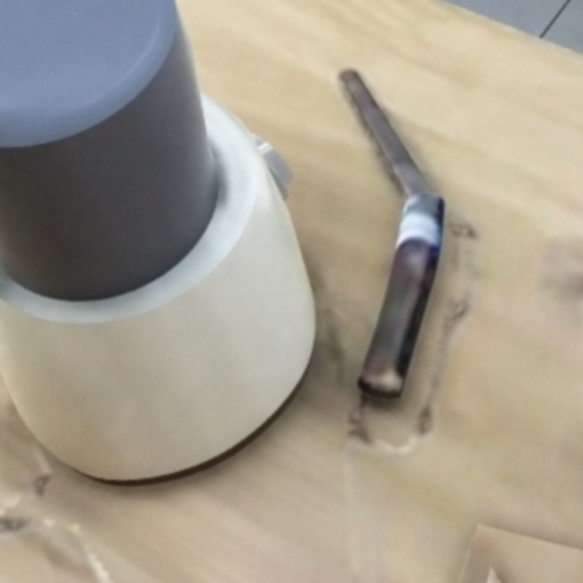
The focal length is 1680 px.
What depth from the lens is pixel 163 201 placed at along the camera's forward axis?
554mm

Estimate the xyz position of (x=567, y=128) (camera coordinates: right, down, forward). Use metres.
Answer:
(0.114, -0.067, 0.687)

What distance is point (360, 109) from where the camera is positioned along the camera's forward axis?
0.708 metres

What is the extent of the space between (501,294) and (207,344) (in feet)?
0.413

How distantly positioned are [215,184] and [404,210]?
0.346ft

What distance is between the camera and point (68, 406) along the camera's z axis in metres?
0.603

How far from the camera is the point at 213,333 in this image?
0.590 meters

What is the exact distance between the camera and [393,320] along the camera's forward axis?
25.09 inches

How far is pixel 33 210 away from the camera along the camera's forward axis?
53.8 centimetres

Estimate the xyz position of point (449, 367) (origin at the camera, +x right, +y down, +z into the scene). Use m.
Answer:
(0.060, 0.029, 0.636)

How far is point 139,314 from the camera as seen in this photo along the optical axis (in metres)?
0.575

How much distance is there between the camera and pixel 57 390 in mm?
600
